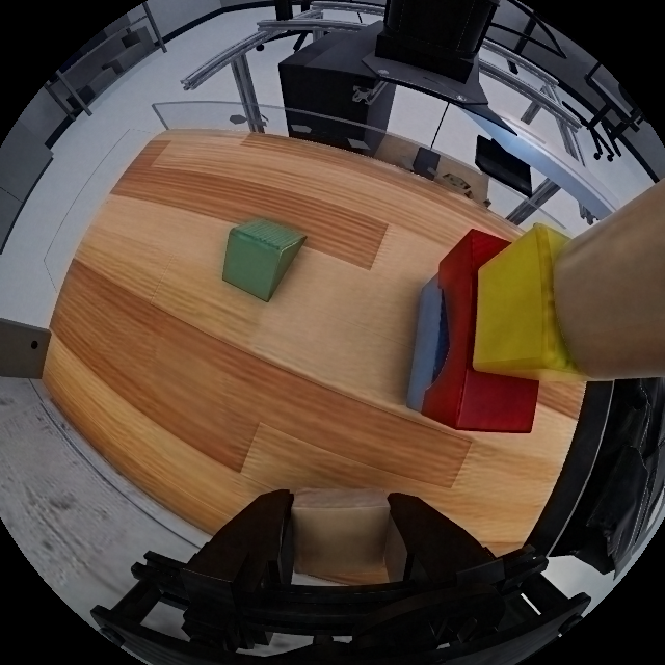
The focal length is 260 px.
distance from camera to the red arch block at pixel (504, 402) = 61 millimetres
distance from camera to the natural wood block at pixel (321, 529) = 63 millimetres
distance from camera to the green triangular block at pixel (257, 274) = 117 millimetres
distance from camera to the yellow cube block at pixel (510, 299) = 47 millimetres
